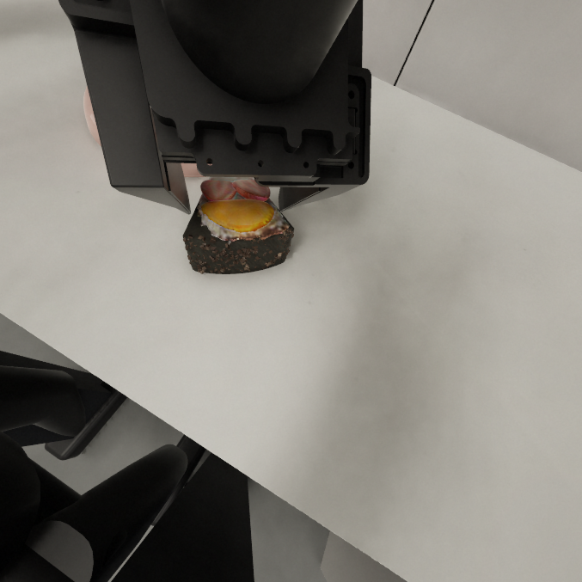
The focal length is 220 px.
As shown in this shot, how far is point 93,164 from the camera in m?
0.210

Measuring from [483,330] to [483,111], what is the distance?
0.425 m

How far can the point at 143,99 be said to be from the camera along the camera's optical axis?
0.307 ft

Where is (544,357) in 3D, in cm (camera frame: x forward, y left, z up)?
(20.4, -22.1, -6.1)

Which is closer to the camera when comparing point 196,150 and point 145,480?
point 196,150

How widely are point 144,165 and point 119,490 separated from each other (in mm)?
396

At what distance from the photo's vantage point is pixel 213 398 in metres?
0.135

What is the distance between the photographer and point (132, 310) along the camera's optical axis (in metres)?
0.152

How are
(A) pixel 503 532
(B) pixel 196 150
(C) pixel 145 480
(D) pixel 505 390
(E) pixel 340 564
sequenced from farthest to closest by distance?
(E) pixel 340 564, (C) pixel 145 480, (D) pixel 505 390, (A) pixel 503 532, (B) pixel 196 150

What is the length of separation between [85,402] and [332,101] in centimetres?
84.0

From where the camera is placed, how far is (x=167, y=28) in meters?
0.075

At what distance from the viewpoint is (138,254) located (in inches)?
6.84

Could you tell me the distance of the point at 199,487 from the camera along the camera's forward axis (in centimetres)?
40.1

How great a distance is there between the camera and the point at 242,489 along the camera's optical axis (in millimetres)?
538

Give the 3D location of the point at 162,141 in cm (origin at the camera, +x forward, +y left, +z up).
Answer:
(8.3, 4.7, 5.3)

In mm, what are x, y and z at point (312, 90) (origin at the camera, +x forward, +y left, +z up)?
(93, -7, 76)

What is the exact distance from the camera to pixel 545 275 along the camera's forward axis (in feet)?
0.850

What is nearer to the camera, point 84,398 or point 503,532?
point 503,532

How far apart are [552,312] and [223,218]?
1.053 ft

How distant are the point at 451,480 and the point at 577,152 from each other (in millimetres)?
568

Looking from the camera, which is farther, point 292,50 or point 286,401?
point 286,401

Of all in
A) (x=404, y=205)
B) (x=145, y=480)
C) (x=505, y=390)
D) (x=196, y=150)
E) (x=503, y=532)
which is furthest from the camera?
(x=145, y=480)

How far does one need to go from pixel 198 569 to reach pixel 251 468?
23.4cm
